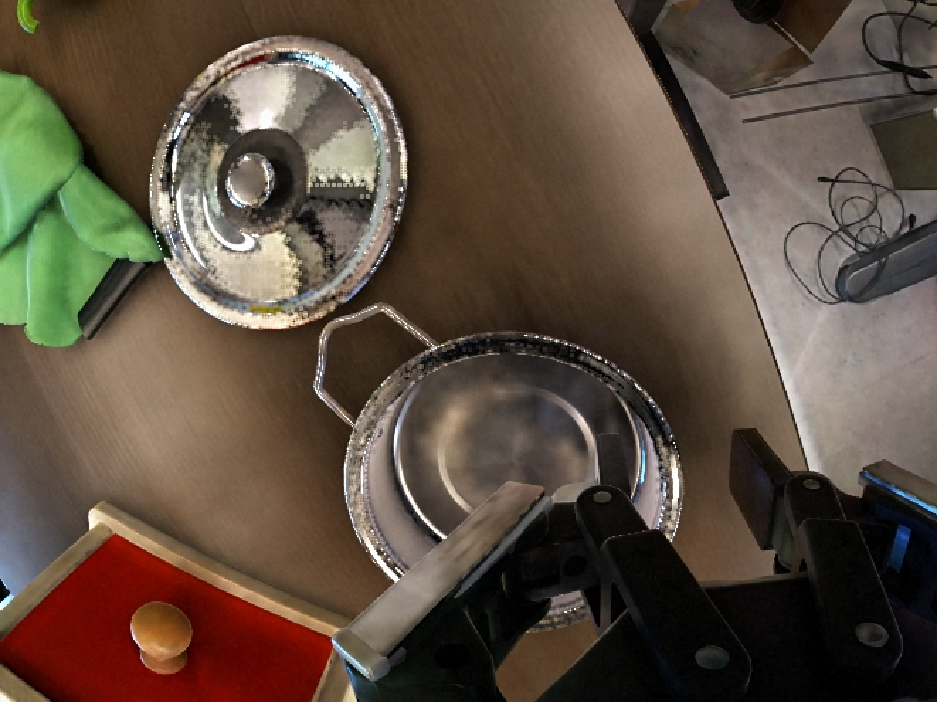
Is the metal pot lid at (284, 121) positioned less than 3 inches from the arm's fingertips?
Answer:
no
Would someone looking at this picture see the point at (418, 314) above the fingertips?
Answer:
Yes.
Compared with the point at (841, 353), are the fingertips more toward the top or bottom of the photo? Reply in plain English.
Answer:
The fingertips are nearer the bottom of the photo than the point at (841, 353).
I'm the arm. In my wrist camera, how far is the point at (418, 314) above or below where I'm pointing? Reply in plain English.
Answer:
Go 1.7 inches up.
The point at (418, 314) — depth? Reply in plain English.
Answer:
Maybe 6.7 inches.
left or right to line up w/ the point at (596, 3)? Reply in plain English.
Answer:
Left, I think.
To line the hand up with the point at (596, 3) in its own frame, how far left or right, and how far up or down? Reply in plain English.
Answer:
You'd move 1.0 inches left and 5.5 inches up.
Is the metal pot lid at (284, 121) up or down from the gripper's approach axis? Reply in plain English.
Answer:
It's up in the gripper's frame.
